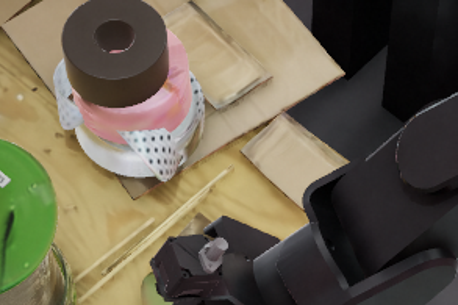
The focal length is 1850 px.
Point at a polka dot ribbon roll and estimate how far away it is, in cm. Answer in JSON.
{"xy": [141, 147], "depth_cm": 108.8}
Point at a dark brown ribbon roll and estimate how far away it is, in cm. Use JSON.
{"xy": [119, 82], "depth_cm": 104.8}
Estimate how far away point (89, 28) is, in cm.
106.1
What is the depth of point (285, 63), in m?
1.171
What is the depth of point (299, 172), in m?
1.132
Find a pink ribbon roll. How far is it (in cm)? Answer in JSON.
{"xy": [150, 114], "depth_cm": 107.8}
